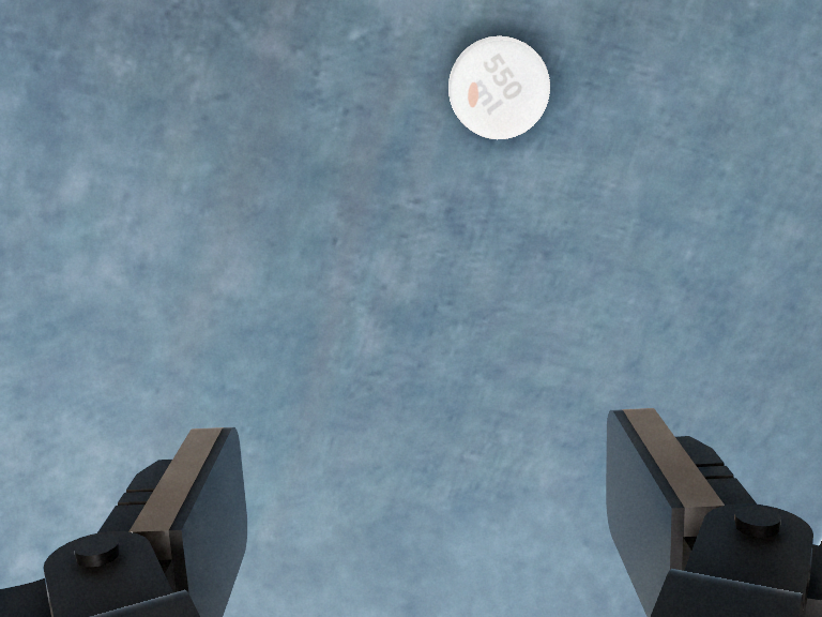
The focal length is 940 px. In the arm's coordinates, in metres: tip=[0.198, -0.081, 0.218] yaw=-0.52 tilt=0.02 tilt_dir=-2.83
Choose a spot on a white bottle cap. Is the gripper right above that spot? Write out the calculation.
White bottle cap: at (505, 69)
Where the gripper would land: (422, 246)
Error right in the picture ≈ 0.029 m
Error up in the picture ≈ 0.058 m
Picture right, in the arm's axes = (cos(yaw), sin(yaw)) = (cos(-0.52), sin(-0.52)) = (0.868, -0.497)
Picture up, in the arm's axes = (-sin(yaw), cos(yaw)) = (0.497, 0.868)
Move = error right · picture right + error up · picture up = 0.029 · (0.868, -0.497) + 0.058 · (0.497, 0.868) = (0.054, 0.036) m
New position = tip + move = (0.198, -0.081) + (0.054, 0.036) = (0.252, -0.045) m
Distance to move = √(0.054² + 0.036²) = 0.065 m
Lined up (within 0.02 m)? 0.065 ≥ 0.02, so no
